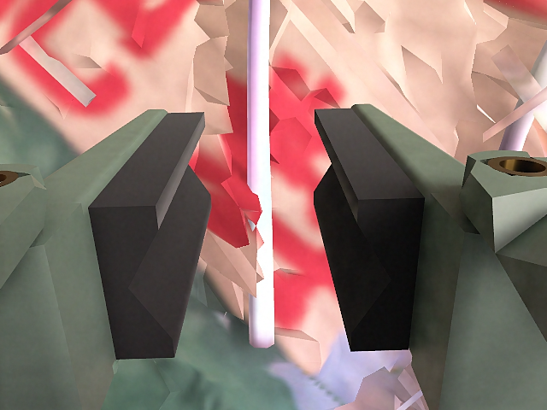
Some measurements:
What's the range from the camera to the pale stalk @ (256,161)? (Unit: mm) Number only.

133

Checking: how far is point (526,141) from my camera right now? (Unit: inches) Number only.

5.3

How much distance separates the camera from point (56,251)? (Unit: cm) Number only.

4.6

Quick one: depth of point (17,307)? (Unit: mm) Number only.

44

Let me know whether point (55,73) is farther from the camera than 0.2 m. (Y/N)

N.

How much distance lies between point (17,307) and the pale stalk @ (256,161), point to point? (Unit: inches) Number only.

3.7

